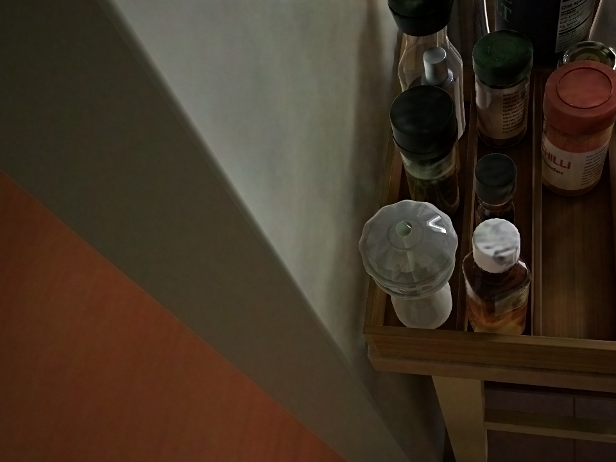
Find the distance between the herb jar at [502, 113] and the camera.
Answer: It's 54.0 centimeters away.
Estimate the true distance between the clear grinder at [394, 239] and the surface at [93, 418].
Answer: That's roughly 138.1 centimeters.
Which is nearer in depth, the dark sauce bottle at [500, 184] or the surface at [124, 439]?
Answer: Looks like the dark sauce bottle at [500, 184].
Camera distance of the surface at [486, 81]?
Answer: It's 51.2 centimeters away.
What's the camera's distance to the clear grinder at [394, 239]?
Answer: Close to 42.4 centimeters.
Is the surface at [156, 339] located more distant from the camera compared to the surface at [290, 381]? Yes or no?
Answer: Yes
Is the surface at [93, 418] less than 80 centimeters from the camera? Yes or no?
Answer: No
